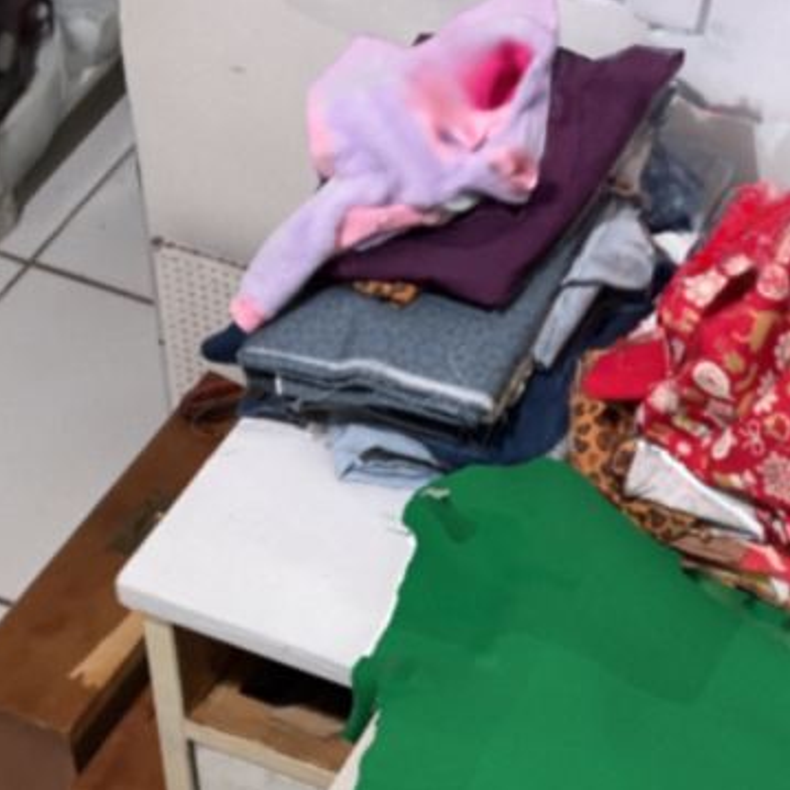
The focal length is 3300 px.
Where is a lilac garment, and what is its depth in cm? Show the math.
Position in the image: (485, 67)
Edges: (347, 46), (424, 226)
Span in the image = √((424 - 347)² + (226 - 46)²) = 196 px
Physical span ≈ 14.8 cm
Distance from the camera = focal length × physical span / span in the image = 3300 × 14.8 / 196 = 249.2 cm
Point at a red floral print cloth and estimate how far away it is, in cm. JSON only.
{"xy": [773, 410], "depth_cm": 224.6}
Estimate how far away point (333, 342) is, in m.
2.350
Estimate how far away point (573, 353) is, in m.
2.398
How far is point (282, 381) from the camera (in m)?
2.373
